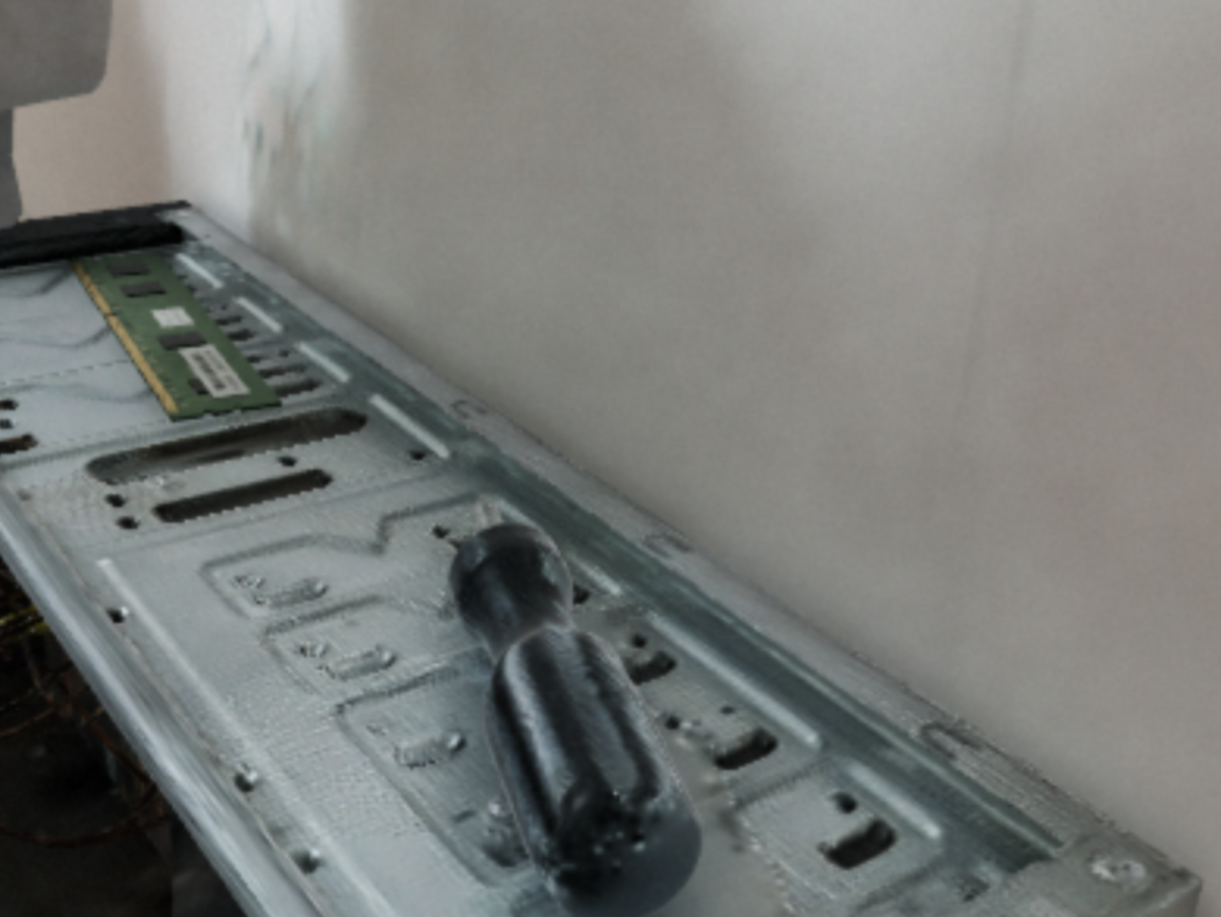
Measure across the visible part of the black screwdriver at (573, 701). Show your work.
True span: about 2.6 cm
Opposite edges: (488, 742), (626, 676)
Span in the image = sqrt((626 - 488)^2 + (742 - 676)^2) = 153 px
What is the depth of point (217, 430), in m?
0.399
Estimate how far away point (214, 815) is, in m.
0.249
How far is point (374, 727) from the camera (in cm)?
28.4
